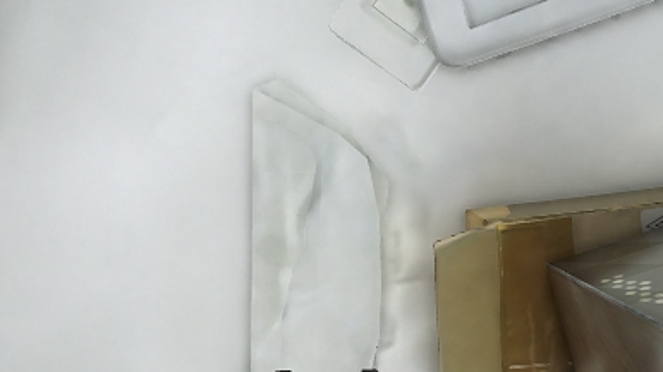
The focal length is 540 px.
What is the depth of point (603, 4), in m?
0.339
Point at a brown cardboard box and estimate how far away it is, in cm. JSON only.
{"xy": [514, 294], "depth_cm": 34.2}
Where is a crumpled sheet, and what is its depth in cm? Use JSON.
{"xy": [340, 283], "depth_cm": 38.9}
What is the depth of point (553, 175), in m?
0.376
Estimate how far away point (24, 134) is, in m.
0.368
